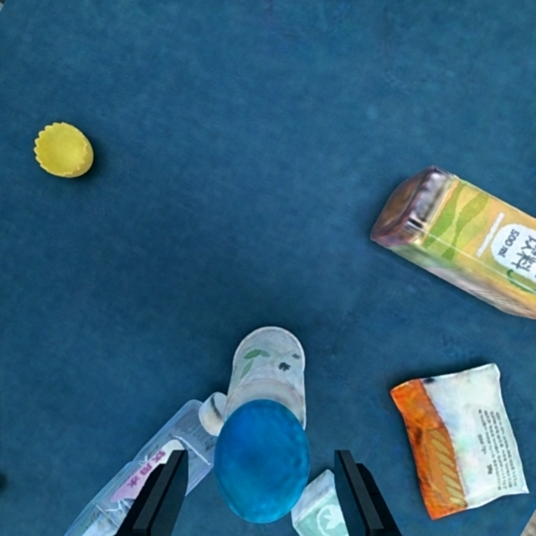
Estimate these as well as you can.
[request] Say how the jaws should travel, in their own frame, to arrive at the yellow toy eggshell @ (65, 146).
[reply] 19.0 cm left / 21.5 cm up / 10.6 cm forward
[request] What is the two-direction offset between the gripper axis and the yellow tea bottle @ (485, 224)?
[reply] 15.7 cm right / 13.1 cm up
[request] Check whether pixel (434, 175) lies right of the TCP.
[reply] Yes
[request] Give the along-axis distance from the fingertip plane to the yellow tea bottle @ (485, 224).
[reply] Around 4.6 cm
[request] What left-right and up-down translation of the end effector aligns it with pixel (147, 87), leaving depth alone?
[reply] 11.2 cm left / 27.3 cm up
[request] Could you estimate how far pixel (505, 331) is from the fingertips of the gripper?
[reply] Around 26.0 cm
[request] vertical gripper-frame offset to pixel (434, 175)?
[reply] 16.6 cm up
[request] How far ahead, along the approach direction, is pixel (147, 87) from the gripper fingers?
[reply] Around 10.9 cm
